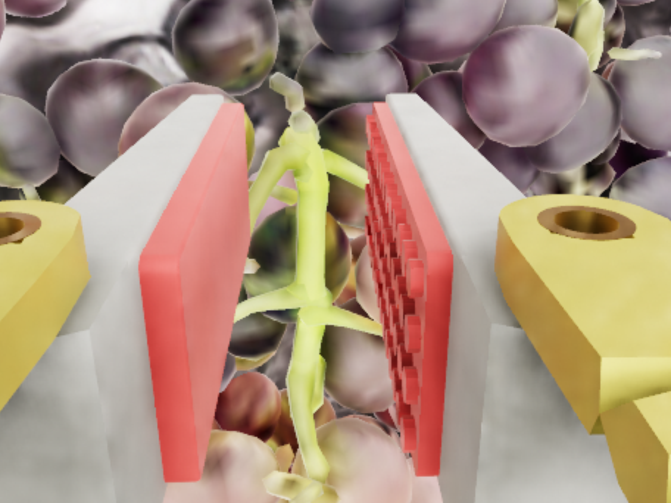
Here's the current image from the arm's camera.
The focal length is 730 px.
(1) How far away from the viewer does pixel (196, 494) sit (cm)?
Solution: It's 14.3 centimetres away.
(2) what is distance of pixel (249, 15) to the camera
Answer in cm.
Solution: Close to 16.4 centimetres.
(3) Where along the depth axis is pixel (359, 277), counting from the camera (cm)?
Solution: Looks like 13.5 centimetres.
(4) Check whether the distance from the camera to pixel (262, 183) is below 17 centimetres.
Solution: Yes
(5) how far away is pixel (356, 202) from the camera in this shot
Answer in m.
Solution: About 0.146 metres from the camera.
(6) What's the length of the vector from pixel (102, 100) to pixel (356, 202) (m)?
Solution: It's about 0.061 metres.
